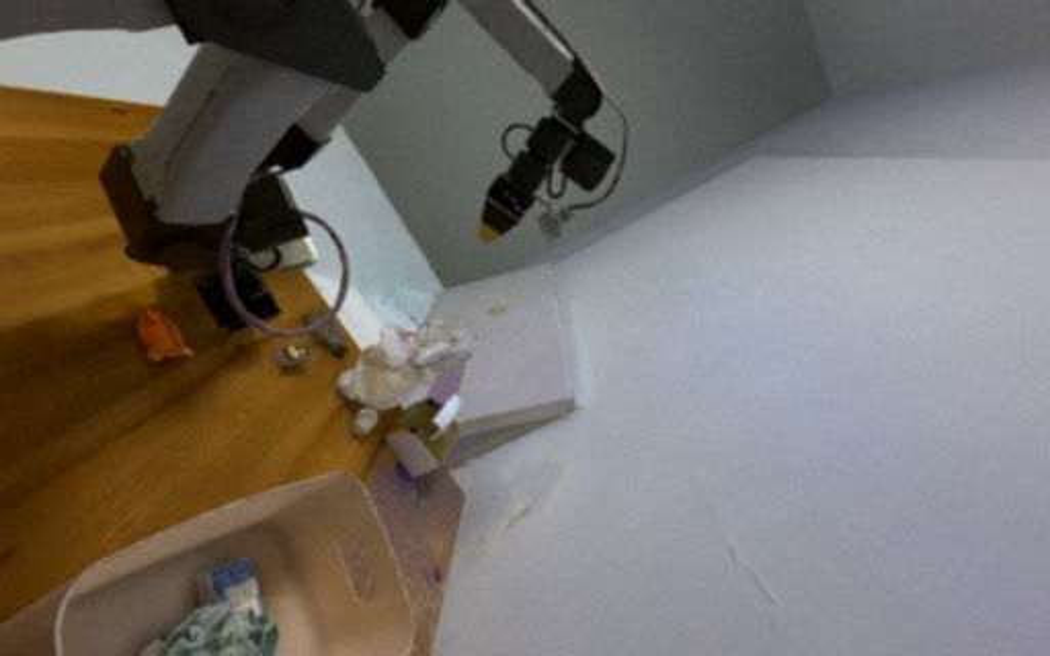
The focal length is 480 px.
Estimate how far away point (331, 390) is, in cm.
72.5
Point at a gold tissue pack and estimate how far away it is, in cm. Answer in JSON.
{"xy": [429, 437], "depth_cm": 80.5}
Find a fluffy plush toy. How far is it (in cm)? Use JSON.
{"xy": [392, 384], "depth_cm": 72.3}
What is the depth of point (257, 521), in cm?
49.5
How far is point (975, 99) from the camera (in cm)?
141.9
